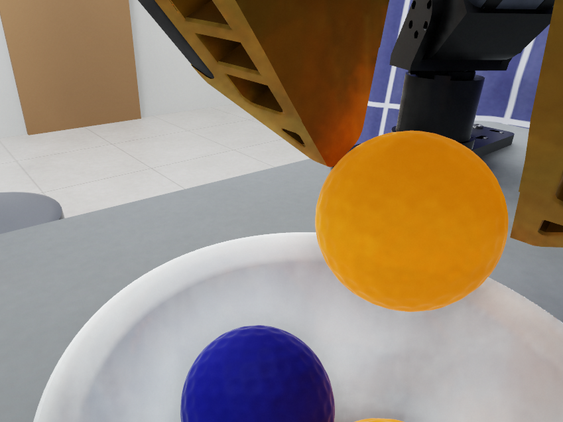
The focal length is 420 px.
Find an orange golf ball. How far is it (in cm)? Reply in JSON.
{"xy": [433, 194], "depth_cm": 7.3}
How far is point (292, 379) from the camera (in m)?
0.093
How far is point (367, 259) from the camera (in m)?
0.078
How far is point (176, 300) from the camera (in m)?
0.118
